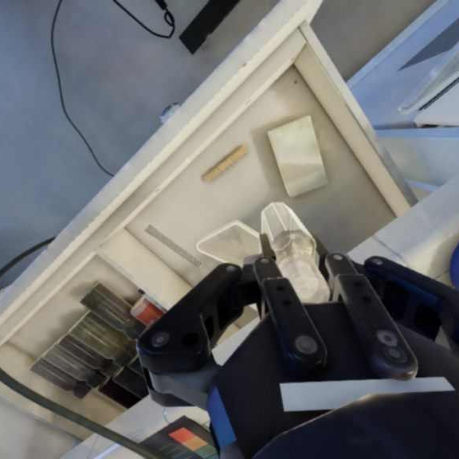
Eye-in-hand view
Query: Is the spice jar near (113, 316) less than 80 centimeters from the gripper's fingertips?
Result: Yep.
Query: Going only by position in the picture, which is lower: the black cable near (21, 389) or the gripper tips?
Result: The black cable near (21, 389).
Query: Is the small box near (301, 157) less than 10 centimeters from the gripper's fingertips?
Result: Nope.
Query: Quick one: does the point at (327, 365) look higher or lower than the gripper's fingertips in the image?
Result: Lower.
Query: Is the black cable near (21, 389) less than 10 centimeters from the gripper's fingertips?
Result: Nope.
